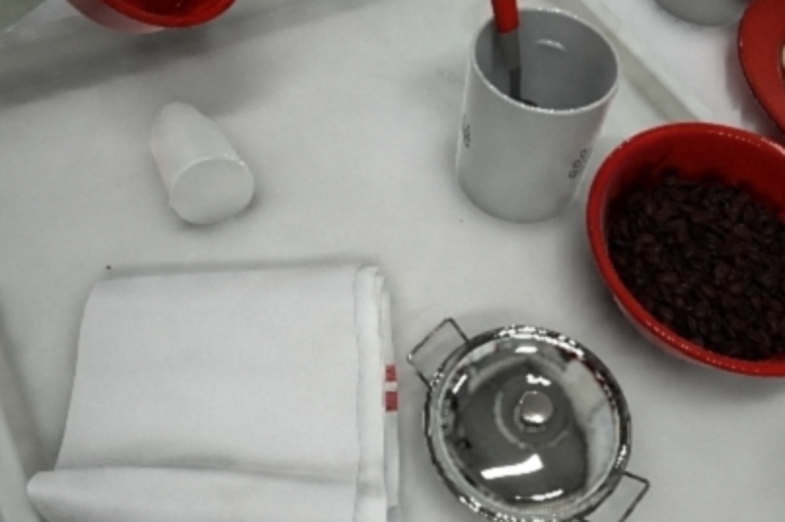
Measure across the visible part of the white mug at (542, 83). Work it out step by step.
Real span ≈ 12.2 cm
Opposite edges: (525, 223), (552, 7)
Span in pixels = √((552 - 525)² + (223 - 7)²) = 218 px
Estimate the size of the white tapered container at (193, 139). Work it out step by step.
Real span ≈ 7.7 cm
Opposite edges: (153, 113), (232, 218)
Span in pixels = √((232 - 153)² + (218 - 113)²) = 131 px
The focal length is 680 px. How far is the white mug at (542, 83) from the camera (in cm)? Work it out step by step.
Depth = focal length × real span / span in pixels = 680 × 12.2 / 218 = 38.1 cm
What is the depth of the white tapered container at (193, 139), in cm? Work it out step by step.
Depth = focal length × real span / span in pixels = 680 × 7.7 / 131 = 40.0 cm
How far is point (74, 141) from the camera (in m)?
0.406
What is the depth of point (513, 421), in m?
0.304
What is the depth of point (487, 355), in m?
0.321
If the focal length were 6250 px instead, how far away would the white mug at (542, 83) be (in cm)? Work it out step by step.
Depth = focal length × real span / span in pixels = 6250 × 12.2 / 218 = 349.8 cm
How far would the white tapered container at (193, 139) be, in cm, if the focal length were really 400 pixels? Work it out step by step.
Depth = focal length × real span / span in pixels = 400 × 7.7 / 131 = 23.5 cm
